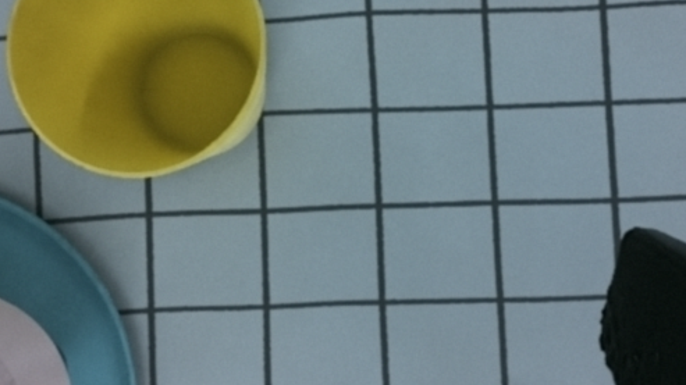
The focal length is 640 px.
Hey, is the yellow cup at (86, 43) within 80 millimetres of your fingertips right now?

No

With 400 millimetres more along my pointing direction, would I still be short of the spot at pixel (343, 50)?

No

Find the left/right offset of the spot at pixel (387, 260) relative to the tips of the gripper.

Right 35 millimetres

Estimate how far the spot at pixel (343, 50) sits to the left or right of the gripper tips.

Right 17 millimetres

